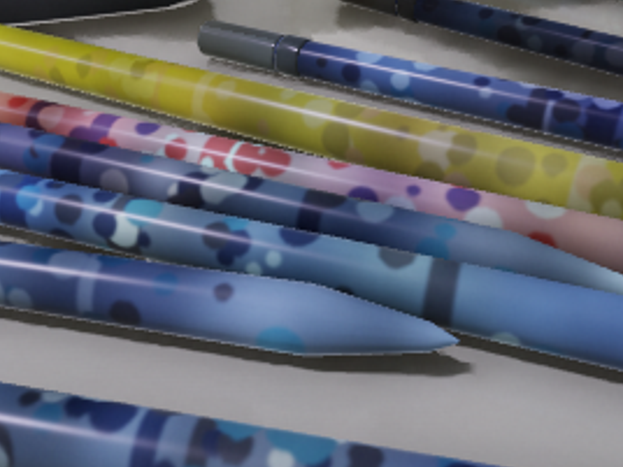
[request] For this image, determine the depth of point 29,256.
[reply] 8 centimetres
[request] Let me know the depth of point 373,68.
[reply] 14 centimetres
[request] Point 312,200 — depth?
[reply] 9 centimetres
[request] Which of point 63,82 and point 54,194 is at the front, depth-wise?
[reply] point 54,194
[request] How far is point 347,321 from me, looking through this camera?
[reply] 8 centimetres
